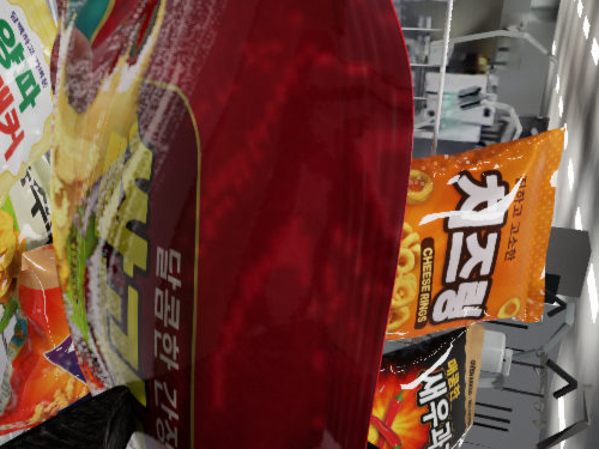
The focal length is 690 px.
pixel (30, 280) depth (from camera) (centimetres) = 53
estimated depth of pixel (215, 431) (centimetres) = 14
camera-nearest of pixel (258, 232) and pixel (44, 10) = pixel (258, 232)
real distance pixel (258, 232) to pixel (215, 431) (centimetres) = 5
